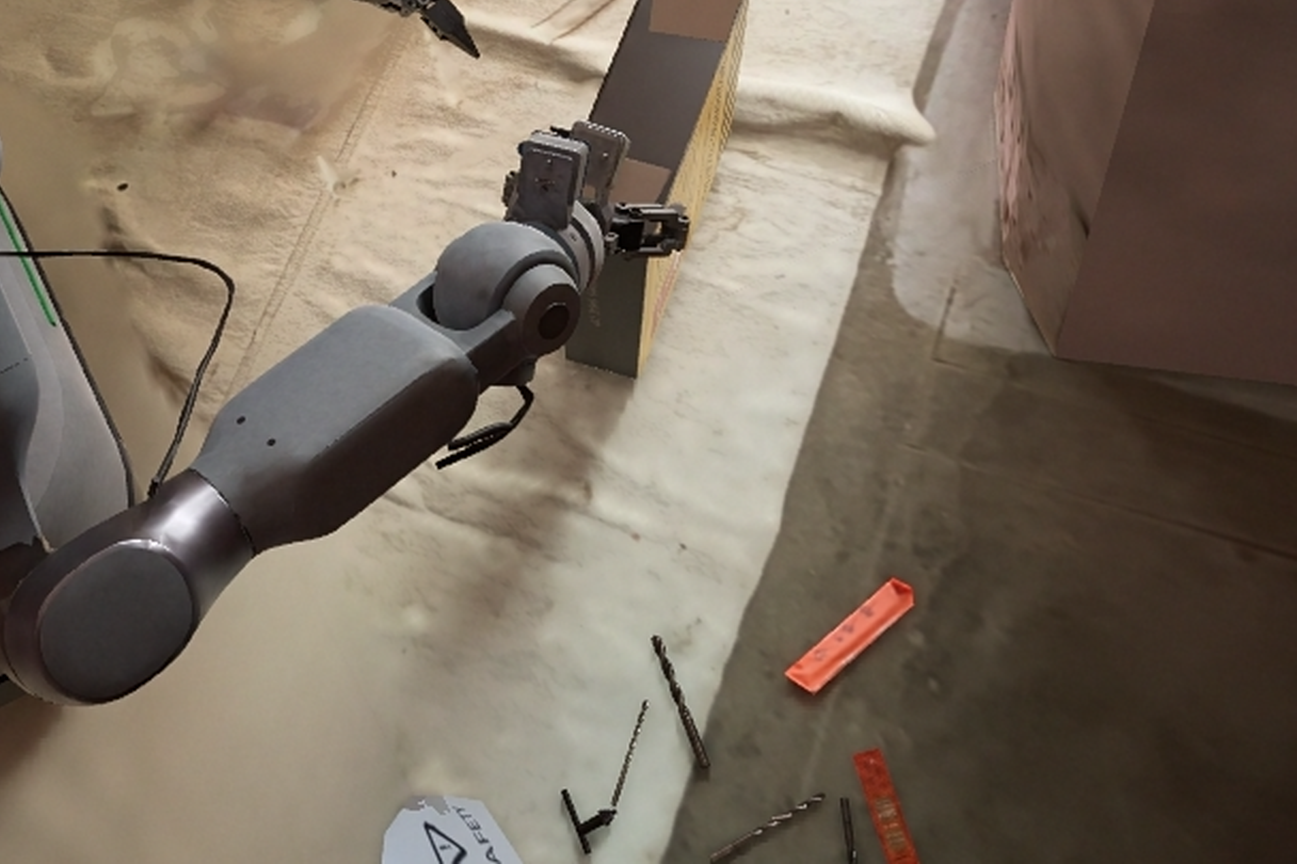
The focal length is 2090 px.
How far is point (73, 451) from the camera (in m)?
1.655
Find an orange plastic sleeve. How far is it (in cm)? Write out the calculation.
Location: (897, 592)
Edge pixels: (798, 684), (909, 586)
Span in the image = √((909 − 798)² + (684 − 586)²) = 148 px
True span ≈ 12.9 cm
Depth = focal length × true span / span in the image = 2090 × 12.9 / 148 = 182.2 cm
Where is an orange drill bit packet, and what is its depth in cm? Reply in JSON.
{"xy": [879, 777], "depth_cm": 167.5}
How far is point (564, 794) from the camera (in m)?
1.690
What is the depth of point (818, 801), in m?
1.668
